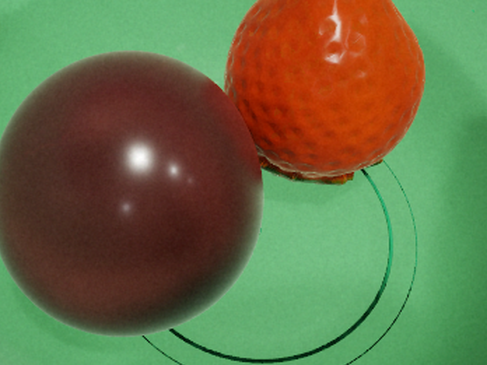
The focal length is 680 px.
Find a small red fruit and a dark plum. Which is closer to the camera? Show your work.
Small red fruit: at (309, 63), depth ≈ 12.9 cm
Dark plum: at (167, 217), depth ≈ 10.7 cm
Compare the depths: 10.7 < 12.9
Closer to the camera: dark plum
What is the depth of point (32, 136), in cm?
11.5
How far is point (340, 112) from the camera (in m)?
0.129
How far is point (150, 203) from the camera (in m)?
0.106
